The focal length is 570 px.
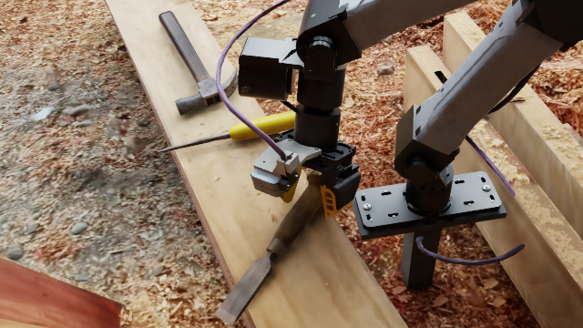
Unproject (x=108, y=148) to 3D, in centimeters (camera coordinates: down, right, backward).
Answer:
(-3.5, -40.6, -126.9)

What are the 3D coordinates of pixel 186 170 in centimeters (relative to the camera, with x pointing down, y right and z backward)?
(1.0, -16.1, -87.7)

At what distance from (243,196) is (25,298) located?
327mm

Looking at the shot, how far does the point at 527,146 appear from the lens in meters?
0.963

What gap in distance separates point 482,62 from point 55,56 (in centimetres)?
125.8

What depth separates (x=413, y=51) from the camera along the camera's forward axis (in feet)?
3.659

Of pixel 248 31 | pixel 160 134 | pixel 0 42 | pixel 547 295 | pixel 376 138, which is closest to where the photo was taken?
pixel 547 295

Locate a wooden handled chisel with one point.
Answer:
(253, 284)

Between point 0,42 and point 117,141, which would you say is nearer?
point 117,141

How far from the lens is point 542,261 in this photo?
2.599 feet

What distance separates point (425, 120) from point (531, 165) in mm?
367

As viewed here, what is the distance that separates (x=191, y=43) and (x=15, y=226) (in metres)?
0.501

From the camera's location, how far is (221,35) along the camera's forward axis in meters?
1.446

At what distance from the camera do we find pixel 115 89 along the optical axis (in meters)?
1.417

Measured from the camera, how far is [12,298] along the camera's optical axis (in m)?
0.758

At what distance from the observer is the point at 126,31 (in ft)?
3.814

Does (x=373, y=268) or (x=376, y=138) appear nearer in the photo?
(x=373, y=268)

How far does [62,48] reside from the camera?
61.53 inches
